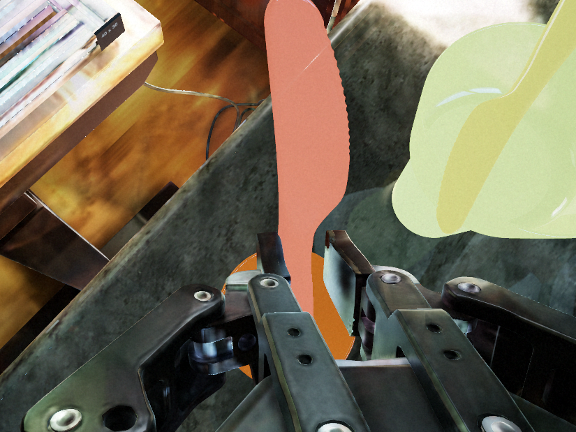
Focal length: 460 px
> To center the yellow plastic utensil @ <501, 123> on the gripper's axis, what sideways and vertical motion is required? I need it in centimeters.
11.1 cm to the right, then 3.8 cm up
> if the hand moves 20 cm straight ahead, does it still fall short of the yellow plastic utensil @ <501, 123>
No
